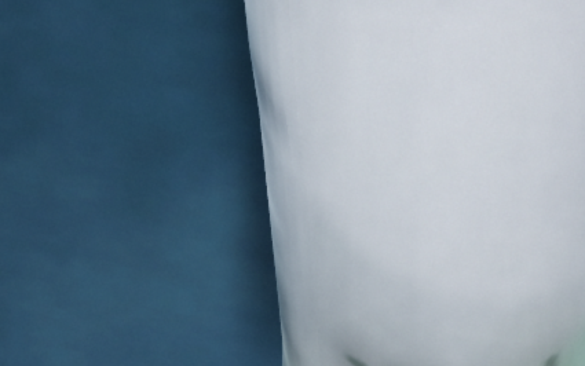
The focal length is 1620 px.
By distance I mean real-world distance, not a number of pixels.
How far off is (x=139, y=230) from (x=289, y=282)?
4.3 cm

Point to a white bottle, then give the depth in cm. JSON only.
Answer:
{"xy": [439, 55], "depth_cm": 12.2}

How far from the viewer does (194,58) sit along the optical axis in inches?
6.89

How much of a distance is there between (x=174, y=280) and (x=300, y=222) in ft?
0.189

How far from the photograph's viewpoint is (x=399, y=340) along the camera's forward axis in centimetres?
14.8

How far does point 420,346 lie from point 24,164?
2.42 inches

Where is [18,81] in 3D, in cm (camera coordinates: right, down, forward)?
(-3.0, -1.1, 18.0)

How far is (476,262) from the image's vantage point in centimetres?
13.9

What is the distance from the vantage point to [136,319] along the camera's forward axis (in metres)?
0.207

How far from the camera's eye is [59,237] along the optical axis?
0.197m

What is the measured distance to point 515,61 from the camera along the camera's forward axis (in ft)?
0.402

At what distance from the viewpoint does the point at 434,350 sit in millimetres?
147

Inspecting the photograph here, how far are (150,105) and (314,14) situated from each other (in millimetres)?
58

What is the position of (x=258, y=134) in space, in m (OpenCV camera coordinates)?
(-0.004, -0.005, 0.182)

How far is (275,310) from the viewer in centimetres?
20.3
